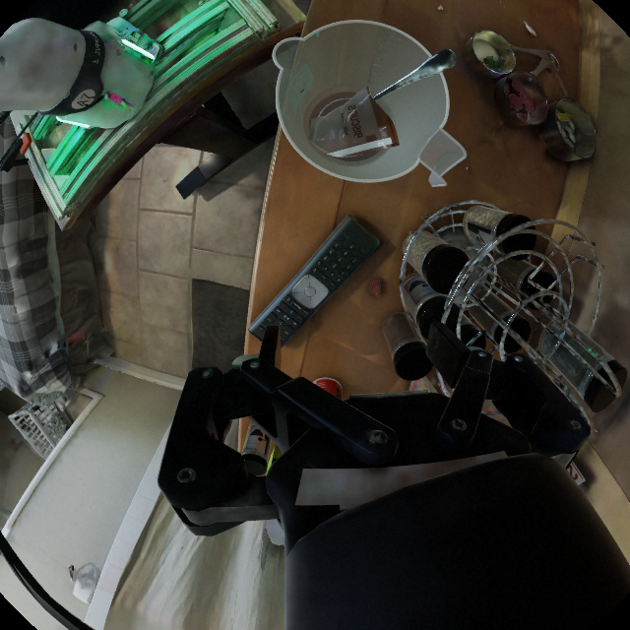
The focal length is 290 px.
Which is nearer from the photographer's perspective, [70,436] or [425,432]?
[425,432]

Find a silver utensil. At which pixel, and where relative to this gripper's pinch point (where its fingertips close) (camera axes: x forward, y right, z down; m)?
(450, 59), offset (-0.040, 0.072, -0.189)

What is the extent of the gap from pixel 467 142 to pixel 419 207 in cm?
10.5

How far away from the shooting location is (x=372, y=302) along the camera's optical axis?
1.194 feet

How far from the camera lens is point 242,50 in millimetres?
291

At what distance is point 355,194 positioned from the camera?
306 millimetres

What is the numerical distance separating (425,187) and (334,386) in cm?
28.8

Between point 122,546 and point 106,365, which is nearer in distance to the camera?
point 122,546

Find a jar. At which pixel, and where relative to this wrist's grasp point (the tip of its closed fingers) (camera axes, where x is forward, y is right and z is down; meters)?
[478,226], offset (0.090, 0.149, -0.101)

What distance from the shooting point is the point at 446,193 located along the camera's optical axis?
29.8 cm

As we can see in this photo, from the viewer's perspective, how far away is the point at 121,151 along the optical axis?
1.181 feet

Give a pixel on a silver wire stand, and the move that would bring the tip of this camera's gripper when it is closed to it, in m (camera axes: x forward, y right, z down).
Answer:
(449, 235), offset (0.144, 0.139, -0.104)

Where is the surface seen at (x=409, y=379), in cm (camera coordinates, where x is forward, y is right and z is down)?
(30.5, 10.5, 7.2)

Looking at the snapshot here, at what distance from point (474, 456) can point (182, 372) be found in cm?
172.5

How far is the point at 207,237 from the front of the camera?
120.8cm

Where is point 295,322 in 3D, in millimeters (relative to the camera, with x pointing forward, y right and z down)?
(349, -23, 9)

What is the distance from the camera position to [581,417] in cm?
6.9

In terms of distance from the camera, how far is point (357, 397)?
0.308ft

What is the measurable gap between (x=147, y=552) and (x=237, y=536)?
1.048 ft

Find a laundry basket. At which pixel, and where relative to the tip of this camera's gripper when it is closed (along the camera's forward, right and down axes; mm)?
[31, 412], offset (875, -1688, 568)

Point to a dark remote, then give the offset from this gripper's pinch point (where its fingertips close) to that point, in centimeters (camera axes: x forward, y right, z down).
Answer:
(317, 283), offset (15.5, -2.0, -4.4)
